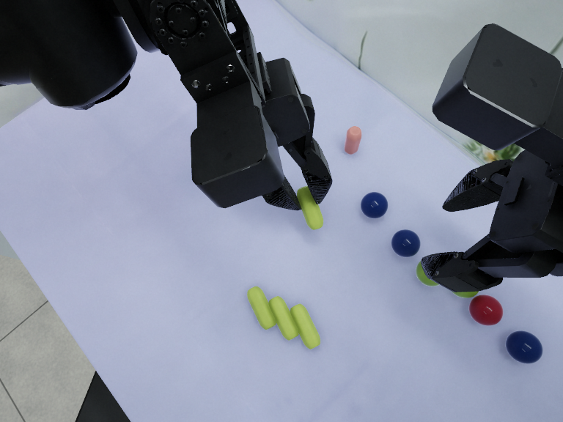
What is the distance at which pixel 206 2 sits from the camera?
0.649 ft

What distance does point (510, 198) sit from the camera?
258 mm

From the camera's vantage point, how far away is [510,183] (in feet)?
0.87

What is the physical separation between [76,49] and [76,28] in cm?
1.2

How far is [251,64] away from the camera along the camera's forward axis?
10.49 inches

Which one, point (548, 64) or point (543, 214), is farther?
point (543, 214)

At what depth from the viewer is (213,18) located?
204 mm

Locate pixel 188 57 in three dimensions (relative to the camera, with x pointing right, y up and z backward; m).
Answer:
(-0.056, 0.092, -0.220)

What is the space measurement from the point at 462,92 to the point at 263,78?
0.15 metres

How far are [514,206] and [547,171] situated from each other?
5.8cm

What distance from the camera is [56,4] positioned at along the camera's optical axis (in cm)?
20.7

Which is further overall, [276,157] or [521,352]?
[521,352]

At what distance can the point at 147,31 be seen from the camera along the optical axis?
227 mm

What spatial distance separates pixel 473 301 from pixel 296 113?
12.00 inches

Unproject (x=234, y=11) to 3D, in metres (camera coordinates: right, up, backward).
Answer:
(-0.037, 0.158, -0.289)

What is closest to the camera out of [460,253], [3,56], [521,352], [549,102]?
[549,102]

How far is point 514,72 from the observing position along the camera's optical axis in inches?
7.04
